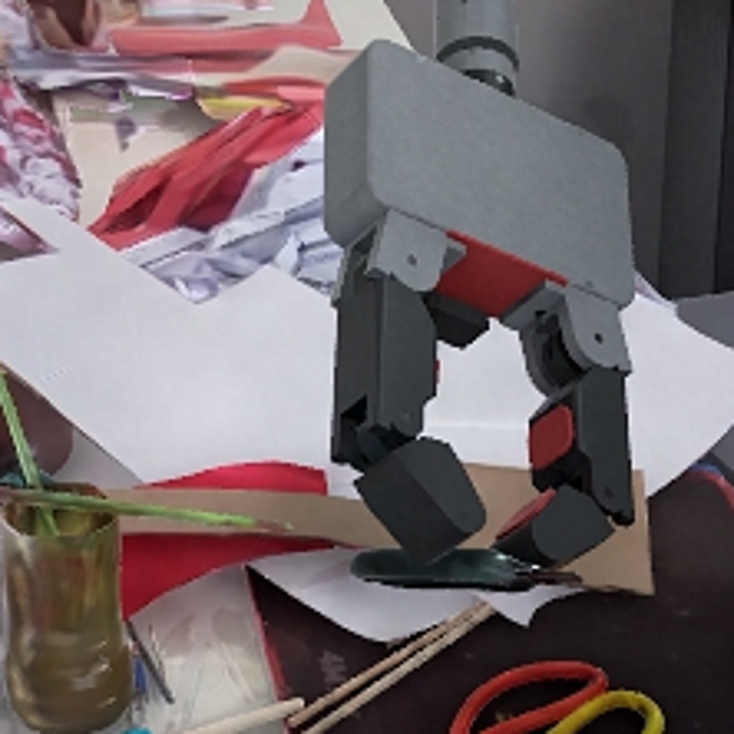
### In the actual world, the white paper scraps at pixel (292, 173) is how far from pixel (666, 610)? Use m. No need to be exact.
0.5m

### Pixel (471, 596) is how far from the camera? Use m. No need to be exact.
1.3m

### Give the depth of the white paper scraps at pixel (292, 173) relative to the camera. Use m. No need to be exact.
1.6m

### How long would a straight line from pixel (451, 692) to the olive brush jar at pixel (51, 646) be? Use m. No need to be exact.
0.2m

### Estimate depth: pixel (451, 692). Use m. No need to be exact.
1.2m

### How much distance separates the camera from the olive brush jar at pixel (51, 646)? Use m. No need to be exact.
1.2m

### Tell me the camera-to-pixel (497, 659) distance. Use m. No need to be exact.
1.2m

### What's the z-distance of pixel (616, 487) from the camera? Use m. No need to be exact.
1.2m

